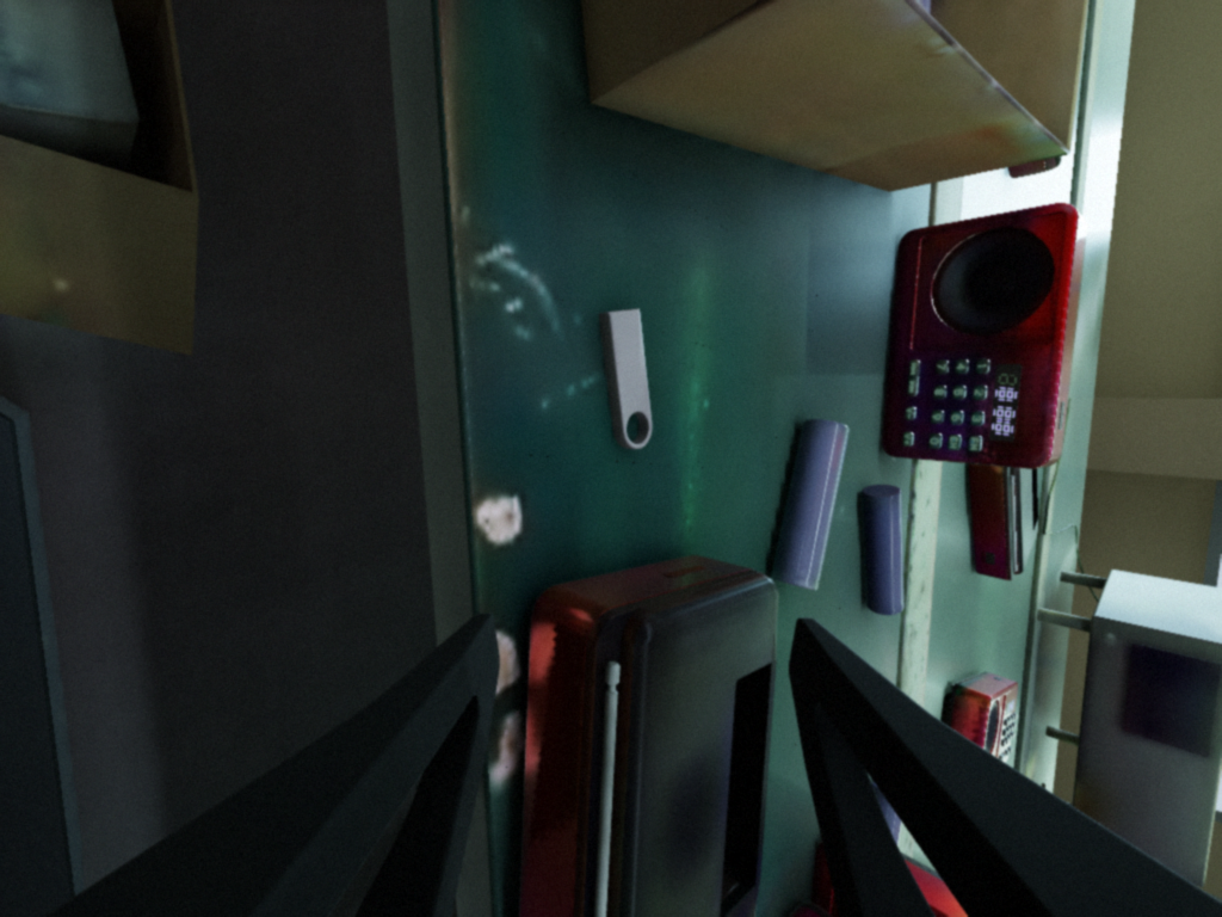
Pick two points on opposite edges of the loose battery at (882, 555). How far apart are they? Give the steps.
True size ≈ 6.7 cm
Endpoints: (881, 484), (884, 614)
Size in pixels = √((884 − 881)² + (614 − 484)²) = 130 px
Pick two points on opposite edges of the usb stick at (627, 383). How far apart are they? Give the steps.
True size ≈ 3.8 cm
Endpoints: (618, 310), (635, 448)
Size in pixels = √((635 − 618)² + (448 − 310)²) = 139 px
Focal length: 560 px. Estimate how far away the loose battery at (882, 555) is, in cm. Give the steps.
Depth = focal length × true size / size in pixels = 560 × 6.7 / 130 = 28.9 cm
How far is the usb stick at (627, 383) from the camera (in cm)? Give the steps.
Depth = focal length × true size / size in pixels = 560 × 3.8 / 139 = 15.3 cm
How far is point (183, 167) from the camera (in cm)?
52.1
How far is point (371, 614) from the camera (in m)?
0.86
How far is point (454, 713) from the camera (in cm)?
8.6
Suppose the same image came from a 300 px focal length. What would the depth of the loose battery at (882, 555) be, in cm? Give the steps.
Depth = focal length × true size / size in pixels = 300 × 6.7 / 130 = 15.5 cm
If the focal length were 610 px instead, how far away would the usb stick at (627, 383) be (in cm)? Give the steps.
Depth = focal length × true size / size in pixels = 610 × 3.8 / 139 = 16.7 cm
